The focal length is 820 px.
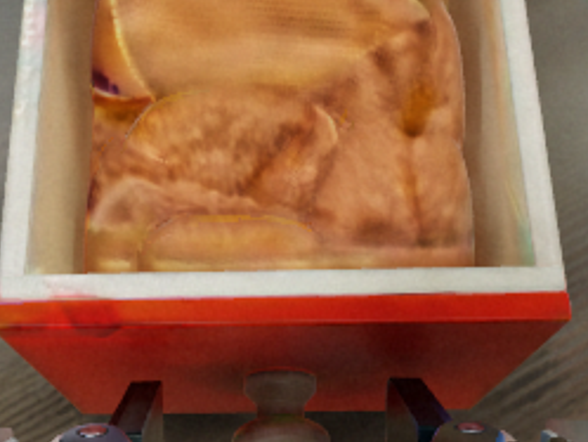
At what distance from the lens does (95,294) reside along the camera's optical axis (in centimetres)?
15.9

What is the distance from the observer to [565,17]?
310 millimetres

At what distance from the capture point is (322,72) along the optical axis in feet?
0.68

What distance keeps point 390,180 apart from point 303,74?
1.39 inches

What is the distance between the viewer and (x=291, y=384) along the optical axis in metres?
0.19

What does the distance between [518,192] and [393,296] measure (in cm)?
3.9

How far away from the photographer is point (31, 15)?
0.19m

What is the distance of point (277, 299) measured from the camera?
0.16 meters

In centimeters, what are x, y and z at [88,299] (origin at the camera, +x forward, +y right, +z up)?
(15.9, -4.1, -1.5)

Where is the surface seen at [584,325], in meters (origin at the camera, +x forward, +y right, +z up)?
(0.261, 0.091, -0.033)

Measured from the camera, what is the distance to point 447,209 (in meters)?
0.19

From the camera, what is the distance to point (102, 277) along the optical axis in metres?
0.16

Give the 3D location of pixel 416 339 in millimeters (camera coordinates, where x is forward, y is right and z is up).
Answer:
(170, 25, -25)

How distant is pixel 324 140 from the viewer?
0.677 feet
